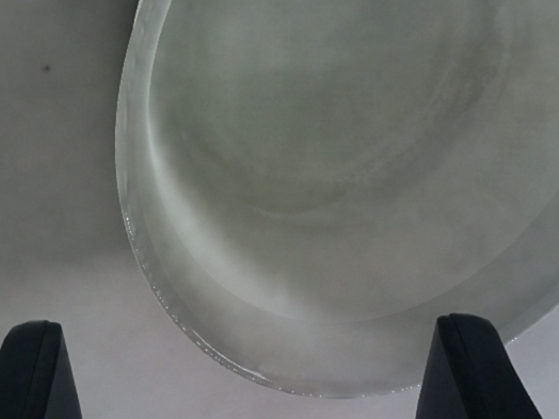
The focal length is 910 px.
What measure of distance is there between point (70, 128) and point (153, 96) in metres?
0.023

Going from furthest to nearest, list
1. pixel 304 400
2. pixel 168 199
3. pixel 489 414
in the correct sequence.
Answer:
pixel 304 400, pixel 168 199, pixel 489 414

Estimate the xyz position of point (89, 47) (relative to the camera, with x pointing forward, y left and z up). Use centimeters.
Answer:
(18.8, 4.0, 3.4)

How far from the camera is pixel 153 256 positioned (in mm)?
154

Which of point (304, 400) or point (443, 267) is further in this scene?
point (304, 400)

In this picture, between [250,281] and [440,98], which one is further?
[440,98]

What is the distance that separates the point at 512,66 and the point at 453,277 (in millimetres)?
53

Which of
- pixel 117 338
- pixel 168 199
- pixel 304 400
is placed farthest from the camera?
pixel 304 400

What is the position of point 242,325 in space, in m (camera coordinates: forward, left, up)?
(0.178, 0.007, -0.023)

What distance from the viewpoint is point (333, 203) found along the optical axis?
22.2 cm

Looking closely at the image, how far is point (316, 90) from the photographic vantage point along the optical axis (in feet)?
0.681

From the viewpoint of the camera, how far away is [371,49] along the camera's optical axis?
21.0cm

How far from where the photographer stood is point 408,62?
0.710ft

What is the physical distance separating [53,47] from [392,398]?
0.153 meters

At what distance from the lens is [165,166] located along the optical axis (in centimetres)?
18.6

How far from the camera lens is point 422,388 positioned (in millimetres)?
112

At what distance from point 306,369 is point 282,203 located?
4.6cm

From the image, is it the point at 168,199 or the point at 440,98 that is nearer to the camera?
the point at 168,199

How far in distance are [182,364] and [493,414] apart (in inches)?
6.05

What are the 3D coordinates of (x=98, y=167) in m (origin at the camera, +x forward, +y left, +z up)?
(0.201, 0.040, 0.009)

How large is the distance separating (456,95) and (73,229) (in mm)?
98

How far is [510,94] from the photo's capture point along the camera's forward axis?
0.724 ft

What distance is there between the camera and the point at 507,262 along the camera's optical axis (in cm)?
21.1
